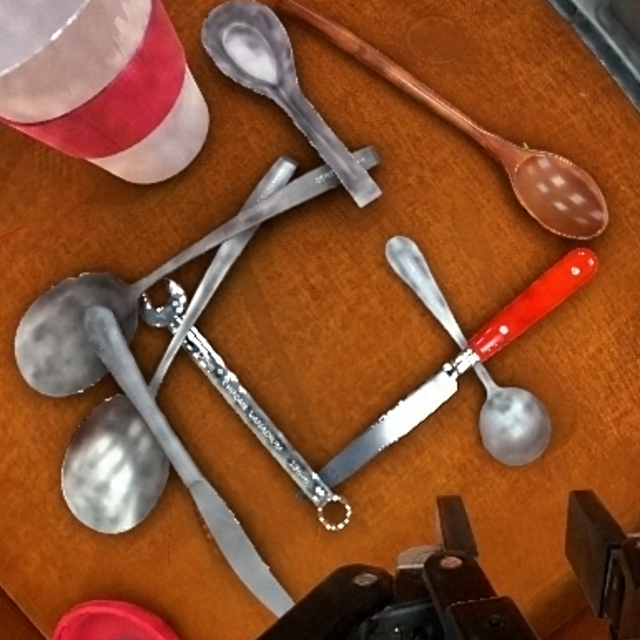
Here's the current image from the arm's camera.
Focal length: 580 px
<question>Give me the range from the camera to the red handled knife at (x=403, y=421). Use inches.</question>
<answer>11.9 inches</answer>
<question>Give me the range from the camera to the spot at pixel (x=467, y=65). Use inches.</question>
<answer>12.4 inches</answer>
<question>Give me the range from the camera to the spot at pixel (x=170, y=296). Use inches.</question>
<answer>12.8 inches</answer>
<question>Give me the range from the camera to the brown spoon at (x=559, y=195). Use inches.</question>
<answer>12.0 inches</answer>
